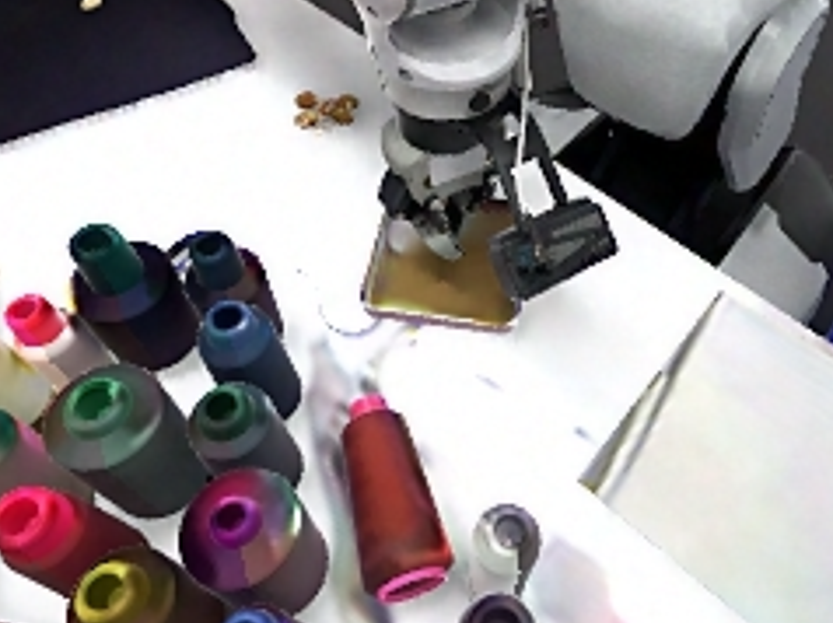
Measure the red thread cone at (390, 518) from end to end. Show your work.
Actual size ≈ 11.4 cm
Endpoints: (352, 403), (416, 594)
Apparent size = √((416 - 352)² + (594 - 403)²) = 201 px
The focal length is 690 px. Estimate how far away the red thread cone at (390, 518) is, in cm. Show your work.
Distance from the camera = focal length · actual size / apparent size = 690 · 11.4 / 201 = 39.1 cm
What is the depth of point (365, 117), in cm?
62.0
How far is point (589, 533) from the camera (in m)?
0.418
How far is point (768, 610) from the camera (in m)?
0.396
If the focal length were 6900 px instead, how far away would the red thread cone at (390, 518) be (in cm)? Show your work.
Distance from the camera = focal length · actual size / apparent size = 6900 · 11.4 / 201 = 391.3 cm
